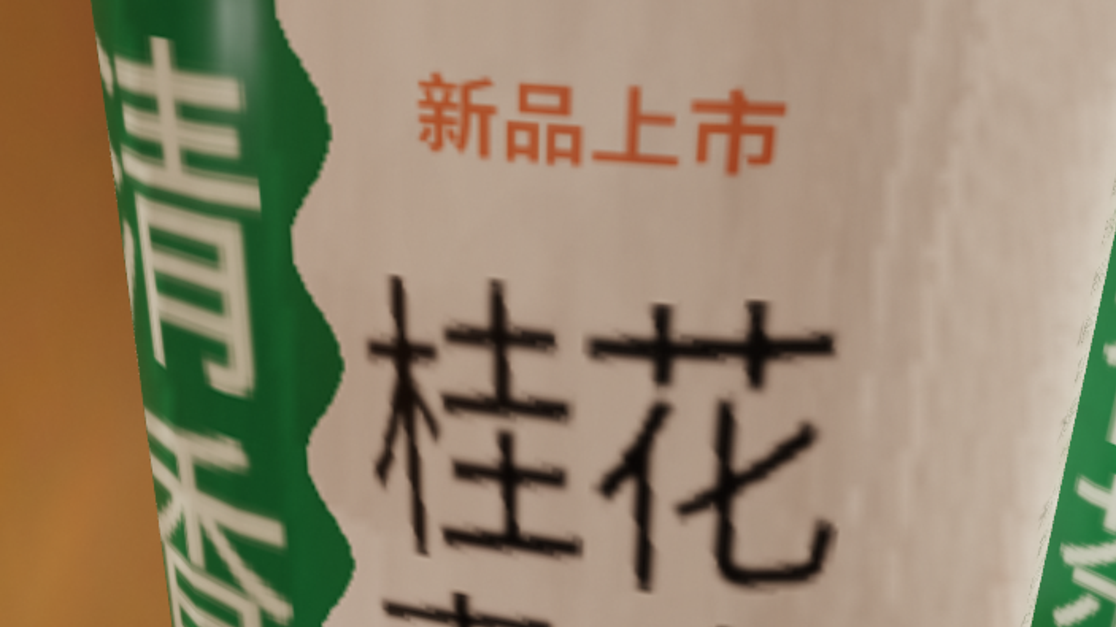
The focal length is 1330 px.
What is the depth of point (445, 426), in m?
0.07
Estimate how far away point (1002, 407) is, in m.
0.07
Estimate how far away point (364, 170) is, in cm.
6.2
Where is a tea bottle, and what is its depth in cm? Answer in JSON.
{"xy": [484, 318], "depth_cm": 6.3}
